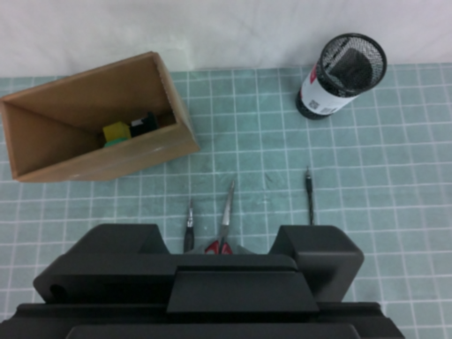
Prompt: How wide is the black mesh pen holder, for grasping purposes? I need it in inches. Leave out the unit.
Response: 3.3

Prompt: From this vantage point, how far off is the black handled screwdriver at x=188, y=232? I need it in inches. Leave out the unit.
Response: 10.6

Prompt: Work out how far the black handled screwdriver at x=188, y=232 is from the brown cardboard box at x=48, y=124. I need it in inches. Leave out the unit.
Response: 10.2

